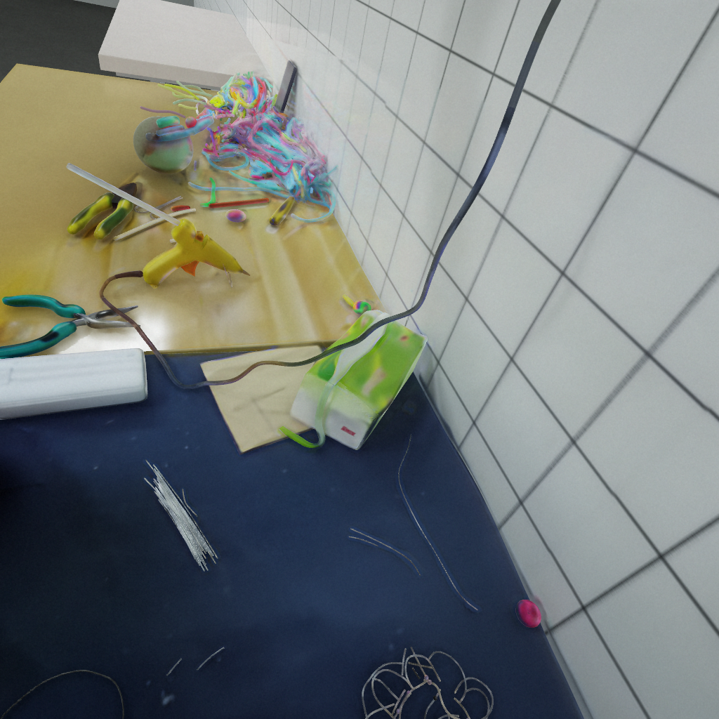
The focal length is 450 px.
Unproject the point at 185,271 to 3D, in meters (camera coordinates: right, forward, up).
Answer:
(-0.257, 0.662, 0.130)

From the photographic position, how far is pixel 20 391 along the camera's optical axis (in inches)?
17.64

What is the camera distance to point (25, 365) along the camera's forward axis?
472mm

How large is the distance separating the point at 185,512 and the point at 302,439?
0.140m

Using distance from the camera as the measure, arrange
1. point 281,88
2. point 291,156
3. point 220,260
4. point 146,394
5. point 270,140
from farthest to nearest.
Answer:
point 281,88 → point 270,140 → point 291,156 → point 220,260 → point 146,394

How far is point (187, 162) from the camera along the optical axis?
913mm

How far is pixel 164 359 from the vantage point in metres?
0.543

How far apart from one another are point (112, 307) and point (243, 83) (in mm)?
1027

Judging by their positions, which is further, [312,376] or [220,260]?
[220,260]

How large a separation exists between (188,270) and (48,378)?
258mm

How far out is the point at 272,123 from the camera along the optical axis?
1.141m

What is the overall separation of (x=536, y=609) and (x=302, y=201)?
82.2 centimetres

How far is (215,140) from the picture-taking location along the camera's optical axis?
1.052 meters

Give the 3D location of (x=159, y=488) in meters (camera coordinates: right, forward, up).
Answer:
(-0.192, 0.430, -0.124)

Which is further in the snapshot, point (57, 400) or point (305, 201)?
point (305, 201)

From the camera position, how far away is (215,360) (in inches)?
22.36

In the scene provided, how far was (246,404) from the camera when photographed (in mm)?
527

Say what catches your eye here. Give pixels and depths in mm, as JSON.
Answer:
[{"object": "green handled pliers", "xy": [81, 317], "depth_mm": 560}, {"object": "white power bank", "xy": [125, 377], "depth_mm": 487}, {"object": "dark cable", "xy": [491, 158], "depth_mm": 283}, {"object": "translucent disc", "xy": [175, 154], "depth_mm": 878}, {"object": "yellow hot glue gun", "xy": [194, 242], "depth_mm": 630}]
